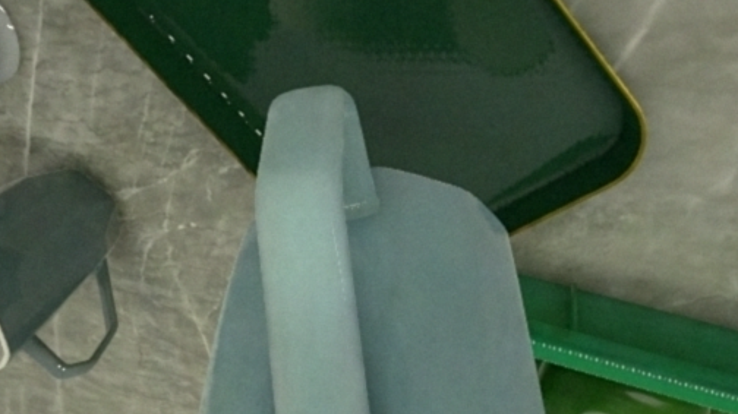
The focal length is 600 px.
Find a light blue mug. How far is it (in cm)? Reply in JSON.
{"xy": [390, 363], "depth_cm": 11.1}
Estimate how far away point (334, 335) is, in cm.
9.6
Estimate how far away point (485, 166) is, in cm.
30.9
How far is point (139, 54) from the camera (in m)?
0.311
